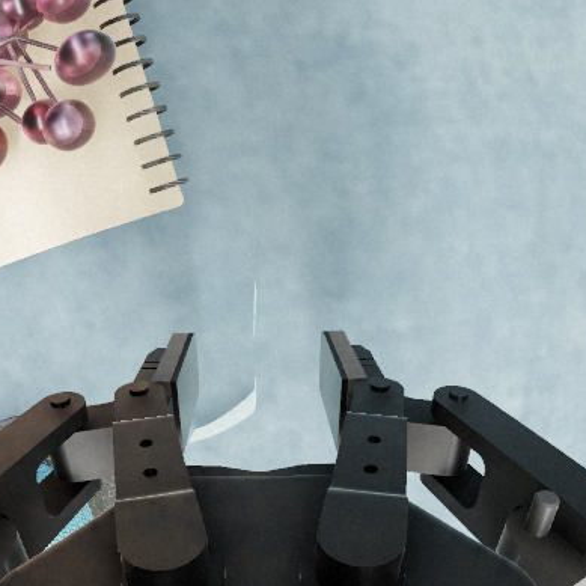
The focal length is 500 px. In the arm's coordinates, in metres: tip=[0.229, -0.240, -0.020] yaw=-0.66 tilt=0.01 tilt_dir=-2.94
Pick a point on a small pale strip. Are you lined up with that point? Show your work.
Small pale strip: pixel (222, 424)
Spot straight below the gripper: (258, 331)
Offset right in the picture ≈ -0.014 m
Offset up in the picture ≈ -0.035 m
Picture right, in the arm's axes = (cos(yaw), sin(yaw)) = (cos(-0.66), sin(-0.66)) = (0.790, -0.613)
Picture up, in the arm's axes = (-sin(yaw), cos(yaw)) = (0.613, 0.790)
Move = offset right × picture right + offset up × picture up = -0.014 × (0.790, -0.613) + (-0.035) × (0.613, 0.790) = (-0.033, -0.019) m
Goal = tip + move = (0.229, -0.240) + (-0.033, -0.019) = (0.196, -0.259) m
Length of the move = √((-0.033)² + (-0.019)²) = 0.038 m
Lined up (within 0.02 m)? 0.038 ≥ 0.02, so no
